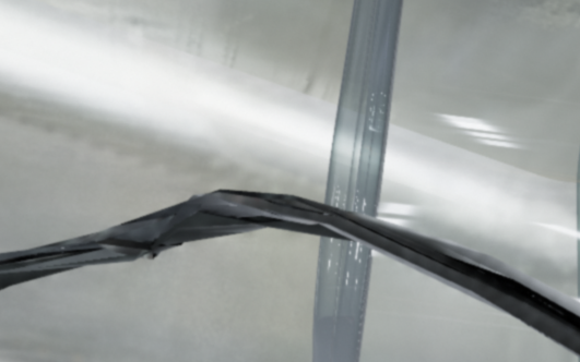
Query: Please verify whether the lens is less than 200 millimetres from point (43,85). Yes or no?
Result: No
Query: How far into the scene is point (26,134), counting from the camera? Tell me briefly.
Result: From the viewpoint of this photo, point (26,134) is 312 millimetres away.
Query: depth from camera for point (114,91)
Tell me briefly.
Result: The distance between the lens and point (114,91) is 322 millimetres.
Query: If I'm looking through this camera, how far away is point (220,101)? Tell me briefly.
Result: Looking through the camera, point (220,101) is about 322 millimetres away.
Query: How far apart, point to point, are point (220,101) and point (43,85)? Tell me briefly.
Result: Measured in 3D, the distance from point (220,101) to point (43,85) is 63 millimetres.
